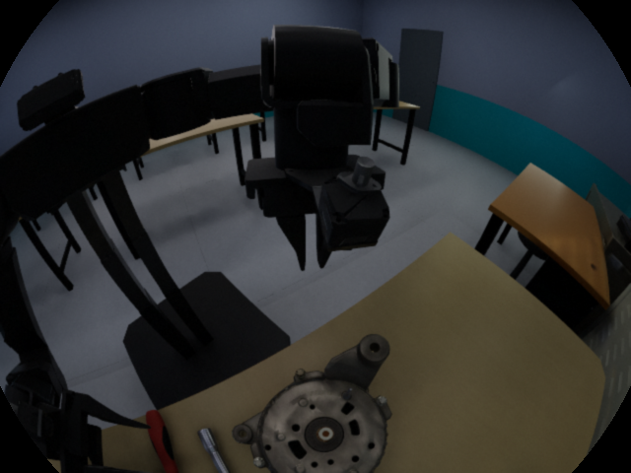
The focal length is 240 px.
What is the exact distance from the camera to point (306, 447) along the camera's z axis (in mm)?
151

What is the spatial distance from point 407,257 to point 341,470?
151.9 cm

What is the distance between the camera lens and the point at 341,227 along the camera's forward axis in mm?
95

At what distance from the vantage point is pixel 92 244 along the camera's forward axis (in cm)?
36.3

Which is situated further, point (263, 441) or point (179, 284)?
point (179, 284)

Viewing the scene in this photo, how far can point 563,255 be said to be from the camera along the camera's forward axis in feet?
1.665

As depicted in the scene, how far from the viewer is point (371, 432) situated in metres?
0.162

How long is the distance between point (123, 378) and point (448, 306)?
1447mm

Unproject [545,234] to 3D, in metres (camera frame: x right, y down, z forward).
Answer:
(0.842, -0.009, 0.593)

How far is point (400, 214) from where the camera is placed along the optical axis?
190.6cm

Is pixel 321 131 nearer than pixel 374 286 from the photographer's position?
Yes

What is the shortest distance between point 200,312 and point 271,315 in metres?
0.392

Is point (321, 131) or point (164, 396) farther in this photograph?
point (164, 396)

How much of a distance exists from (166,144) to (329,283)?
1.280 metres

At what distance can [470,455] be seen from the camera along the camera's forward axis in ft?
0.630

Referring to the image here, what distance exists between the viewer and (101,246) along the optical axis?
1.257 feet

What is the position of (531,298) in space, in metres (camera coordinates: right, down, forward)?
(0.520, 0.148, 0.398)
